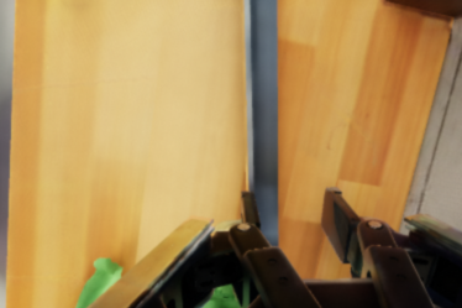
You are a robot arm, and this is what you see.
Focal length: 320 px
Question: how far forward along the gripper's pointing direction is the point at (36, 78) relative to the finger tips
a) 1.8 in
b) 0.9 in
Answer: a

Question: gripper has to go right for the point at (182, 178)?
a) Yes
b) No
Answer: b

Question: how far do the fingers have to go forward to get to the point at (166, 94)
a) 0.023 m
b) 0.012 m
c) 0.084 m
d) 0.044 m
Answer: d

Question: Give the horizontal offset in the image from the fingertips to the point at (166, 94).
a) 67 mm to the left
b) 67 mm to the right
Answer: a

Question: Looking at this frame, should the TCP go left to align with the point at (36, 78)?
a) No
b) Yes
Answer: b

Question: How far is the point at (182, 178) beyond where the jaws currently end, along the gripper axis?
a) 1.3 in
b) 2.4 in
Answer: a

